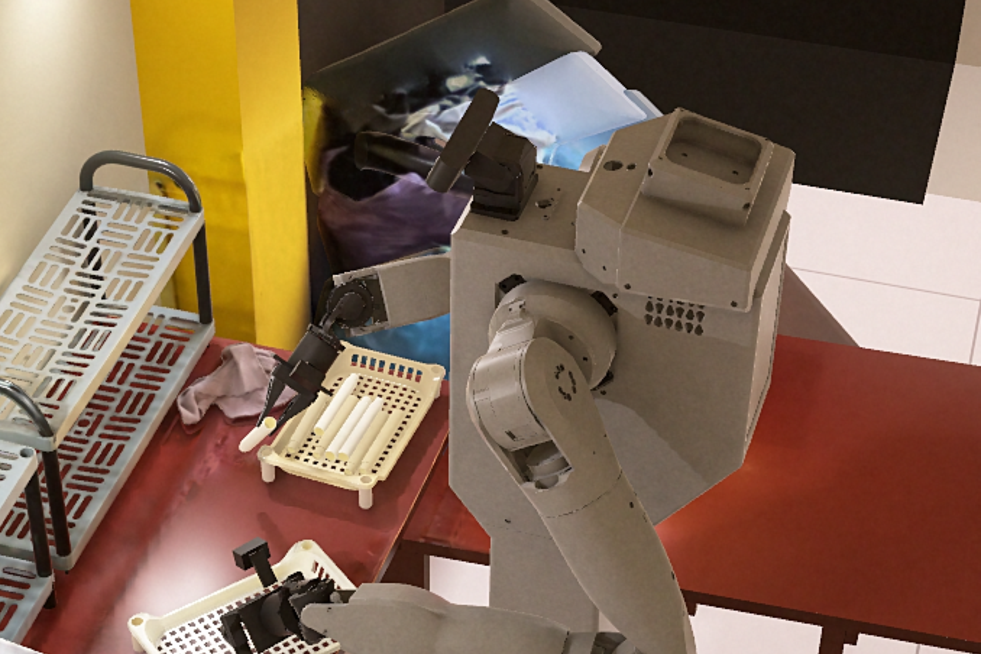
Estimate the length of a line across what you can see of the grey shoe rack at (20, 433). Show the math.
Real size ≈ 32.3 cm
Edge pixels: (7, 286), (169, 407)
Size in the image = √((169 - 7)² + (407 - 286)²) = 202 px
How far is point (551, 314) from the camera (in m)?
2.710
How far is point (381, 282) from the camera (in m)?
3.256
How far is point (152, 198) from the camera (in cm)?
352.9
